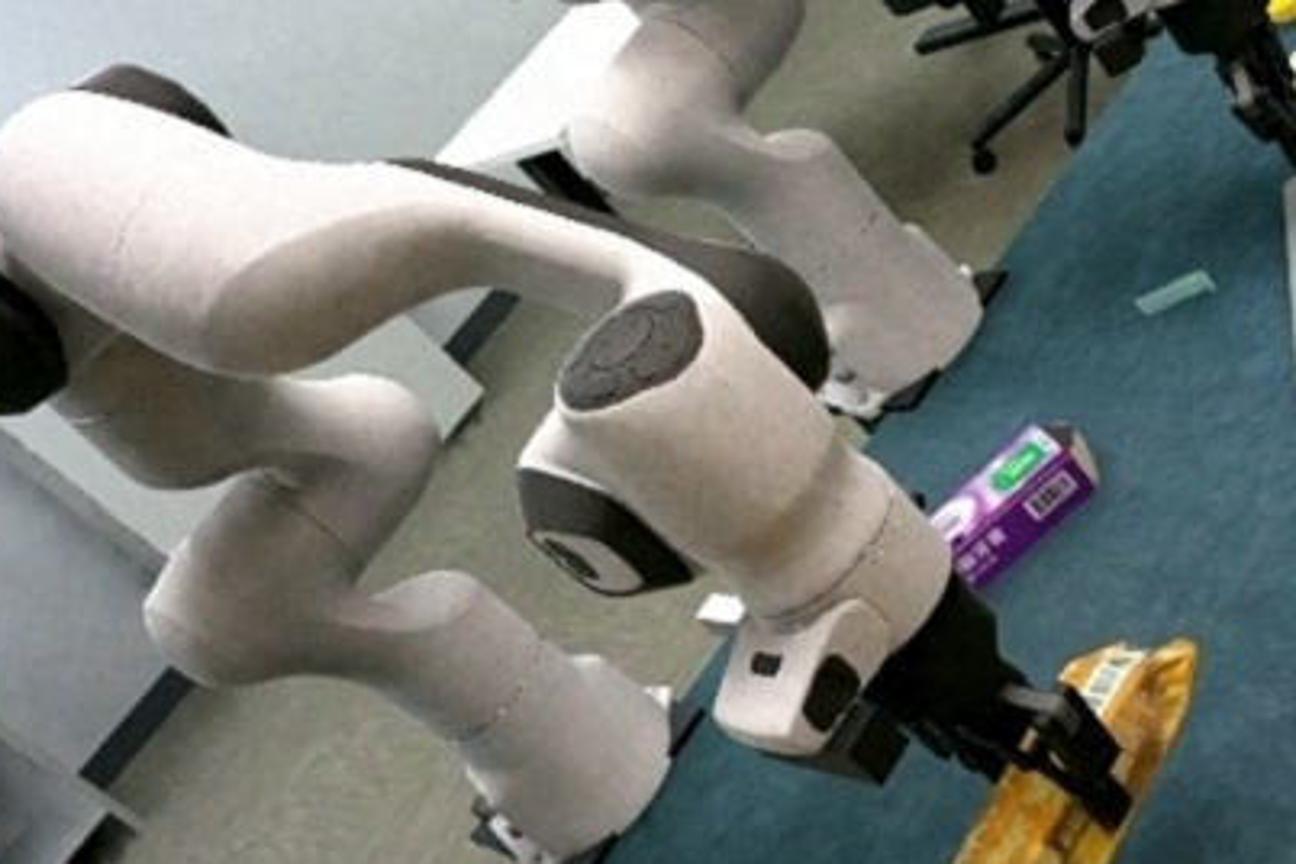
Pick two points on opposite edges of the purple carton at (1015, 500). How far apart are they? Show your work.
Physical size ≈ 7.0 cm
Opposite edges: (986, 467), (1046, 535)
Size in pixels = sqrt((1046 - 986)^2 + (535 - 467)^2) = 91 px
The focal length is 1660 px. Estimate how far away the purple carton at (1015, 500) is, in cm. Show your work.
Depth = focal length * physical size / size in pixels = 1660 * 7.0 / 91 = 127.7 cm
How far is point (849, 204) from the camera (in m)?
1.434
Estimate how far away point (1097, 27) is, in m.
1.159
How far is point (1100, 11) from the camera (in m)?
1.150
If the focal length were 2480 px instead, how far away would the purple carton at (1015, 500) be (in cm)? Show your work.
Depth = focal length * physical size / size in pixels = 2480 * 7.0 / 91 = 190.8 cm
